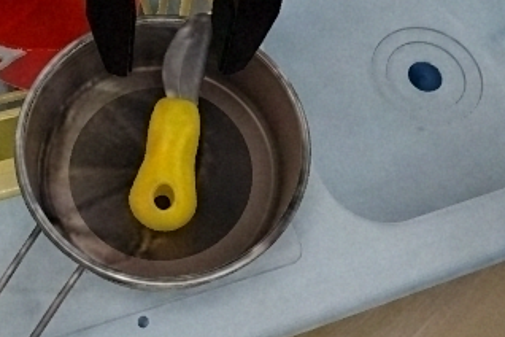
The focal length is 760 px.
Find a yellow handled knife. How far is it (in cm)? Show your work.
Position in the image: (164, 178)
Endpoints: (160, 230), (179, 28)
Span in the image = sqrt((179 - 160)^2 + (230 - 28)^2) = 203 px
True span ≈ 7.2 cm
Distance = focal length * true span / span in the image = 760 * 7.2 / 203 = 27.0 cm
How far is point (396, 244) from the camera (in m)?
0.28
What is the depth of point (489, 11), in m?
0.42
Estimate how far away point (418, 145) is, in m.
0.37
